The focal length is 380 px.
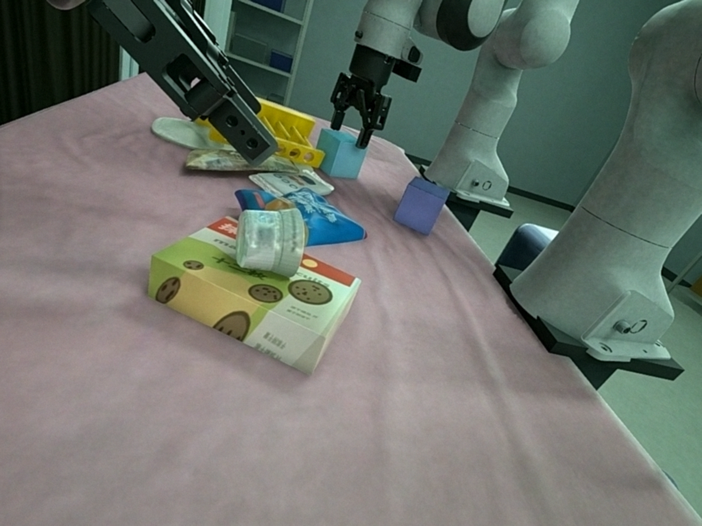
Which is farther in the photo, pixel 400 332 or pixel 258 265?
pixel 400 332

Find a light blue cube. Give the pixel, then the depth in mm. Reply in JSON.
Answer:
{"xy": [340, 156], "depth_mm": 728}

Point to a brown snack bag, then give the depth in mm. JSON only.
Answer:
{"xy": [218, 160], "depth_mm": 558}

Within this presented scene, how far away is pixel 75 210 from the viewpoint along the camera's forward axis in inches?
15.21

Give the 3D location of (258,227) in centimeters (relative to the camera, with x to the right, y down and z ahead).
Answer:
(-7.2, -2.8, 29.9)

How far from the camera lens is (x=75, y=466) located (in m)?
0.202

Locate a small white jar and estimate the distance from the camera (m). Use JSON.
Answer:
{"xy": [254, 239], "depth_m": 0.297}

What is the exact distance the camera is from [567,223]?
1.606ft

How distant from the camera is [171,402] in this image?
249mm

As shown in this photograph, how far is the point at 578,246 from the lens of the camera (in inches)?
18.21

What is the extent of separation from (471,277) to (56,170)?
54.6cm

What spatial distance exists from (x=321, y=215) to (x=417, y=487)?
0.339 metres

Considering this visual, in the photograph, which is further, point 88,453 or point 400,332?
point 400,332

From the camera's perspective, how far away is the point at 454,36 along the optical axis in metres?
0.604

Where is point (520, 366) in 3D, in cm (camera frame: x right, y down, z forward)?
(18.3, 11.2, 41.5)

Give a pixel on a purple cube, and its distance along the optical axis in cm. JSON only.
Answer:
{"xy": [418, 211], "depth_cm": 63.6}

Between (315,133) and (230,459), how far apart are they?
887 mm

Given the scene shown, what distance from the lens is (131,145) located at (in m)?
0.561

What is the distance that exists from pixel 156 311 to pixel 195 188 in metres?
0.253

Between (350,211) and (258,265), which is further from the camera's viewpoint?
(350,211)

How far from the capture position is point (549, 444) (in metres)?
0.330
